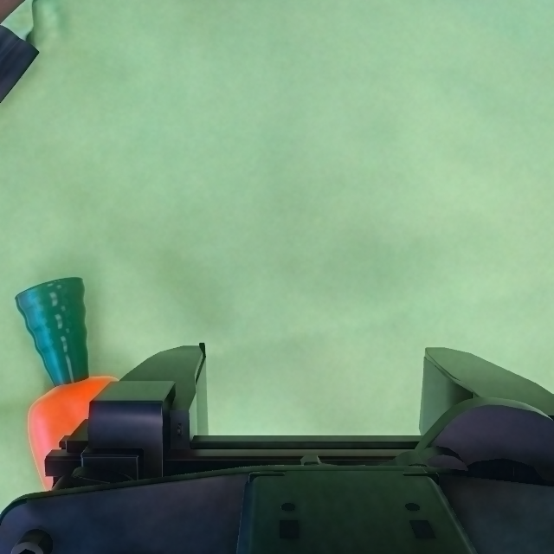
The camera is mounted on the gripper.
- distance camera to the spot at x=456, y=437: 9 centimeters.
- distance between the spot at x=459, y=443 and the spot at x=12, y=439: 15 centimeters.
- viewer distance to the spot at x=530, y=228: 21 centimeters.
